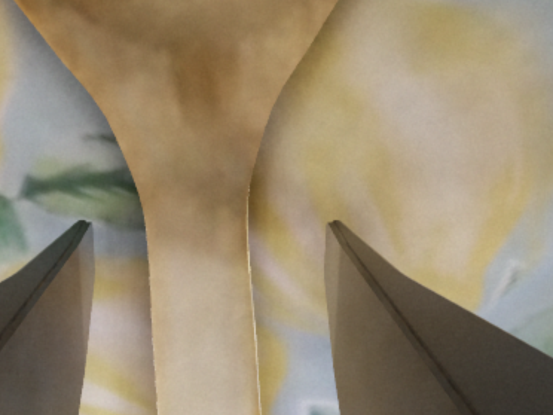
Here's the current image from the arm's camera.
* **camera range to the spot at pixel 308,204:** 13.0cm
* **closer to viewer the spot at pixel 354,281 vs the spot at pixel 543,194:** The spot at pixel 354,281
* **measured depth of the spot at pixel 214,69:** 10.3cm
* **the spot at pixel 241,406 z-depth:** 15.4cm
